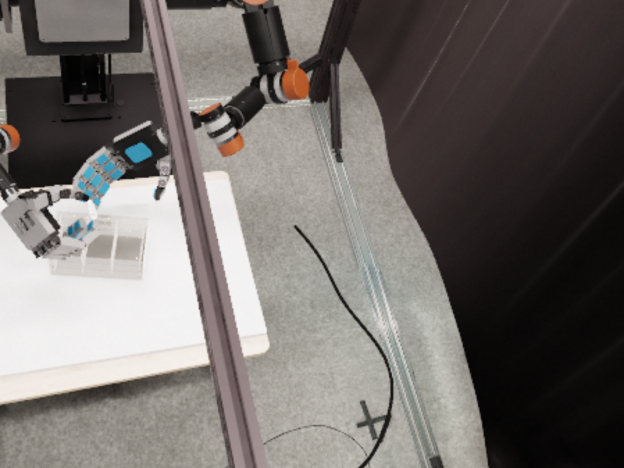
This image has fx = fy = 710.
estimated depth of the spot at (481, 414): 2.6 m
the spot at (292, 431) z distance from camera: 2.5 m
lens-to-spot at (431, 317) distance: 2.8 m
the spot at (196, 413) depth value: 2.4 m
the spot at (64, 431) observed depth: 2.3 m
